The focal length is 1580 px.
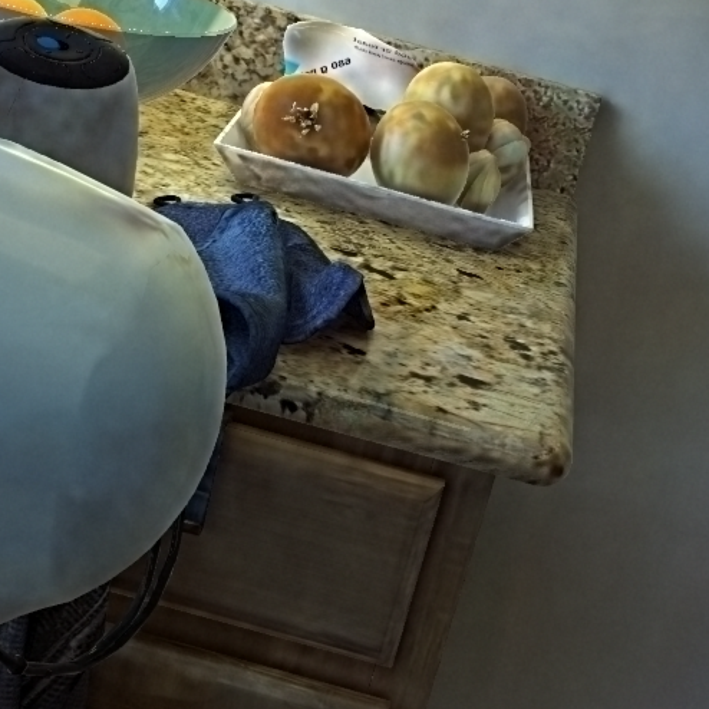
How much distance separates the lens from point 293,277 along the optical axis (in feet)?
3.46

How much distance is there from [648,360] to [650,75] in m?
0.29

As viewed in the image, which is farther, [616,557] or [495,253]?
[616,557]

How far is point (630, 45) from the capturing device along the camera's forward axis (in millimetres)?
1512

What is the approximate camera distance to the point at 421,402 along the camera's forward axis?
3.187ft

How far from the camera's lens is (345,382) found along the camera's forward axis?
972 mm

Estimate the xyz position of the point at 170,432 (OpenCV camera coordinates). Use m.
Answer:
(-0.040, 0.017, 0.348)

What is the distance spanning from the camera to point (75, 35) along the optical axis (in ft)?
2.46

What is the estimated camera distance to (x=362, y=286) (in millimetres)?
1018

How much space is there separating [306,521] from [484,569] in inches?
29.33

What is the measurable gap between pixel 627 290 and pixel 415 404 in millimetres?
679

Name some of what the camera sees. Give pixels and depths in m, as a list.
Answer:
- white tray (238, 157): 1.286 m
- blue cloth (336, 293): 1.002 m

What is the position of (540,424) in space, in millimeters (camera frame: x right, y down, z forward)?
(116, 44, 985)

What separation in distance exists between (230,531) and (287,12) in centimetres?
67.7

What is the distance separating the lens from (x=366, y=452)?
39.83 inches

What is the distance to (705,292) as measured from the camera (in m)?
1.58

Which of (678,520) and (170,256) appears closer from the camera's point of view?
(170,256)

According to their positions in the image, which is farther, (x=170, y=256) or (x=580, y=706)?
(x=580, y=706)
